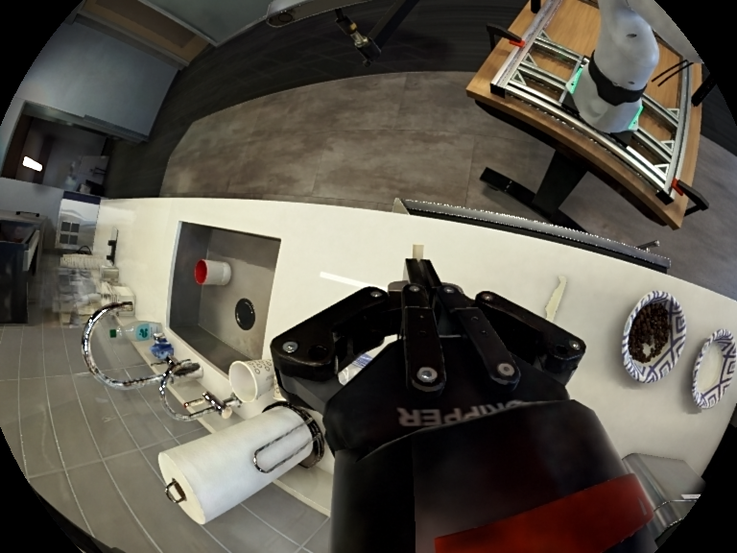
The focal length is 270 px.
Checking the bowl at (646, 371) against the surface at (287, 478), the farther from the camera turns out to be the surface at (287, 478).
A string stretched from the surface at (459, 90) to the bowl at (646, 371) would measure 157.8 cm.
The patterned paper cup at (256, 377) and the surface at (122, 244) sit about 149.8 cm from each other.
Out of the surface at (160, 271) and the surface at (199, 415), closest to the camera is the surface at (199, 415).
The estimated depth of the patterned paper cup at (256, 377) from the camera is 47.3 cm.
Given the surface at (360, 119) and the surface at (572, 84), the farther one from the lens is the surface at (360, 119).
